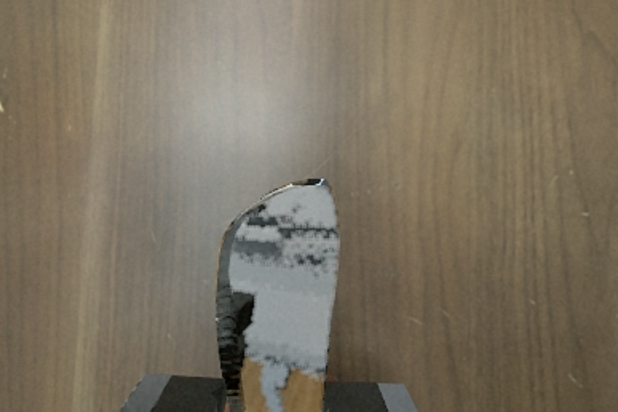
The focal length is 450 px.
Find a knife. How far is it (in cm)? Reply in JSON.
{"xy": [272, 241], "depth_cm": 5.1}
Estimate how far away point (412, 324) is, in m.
0.228
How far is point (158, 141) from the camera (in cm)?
23.9
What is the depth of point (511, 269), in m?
0.228
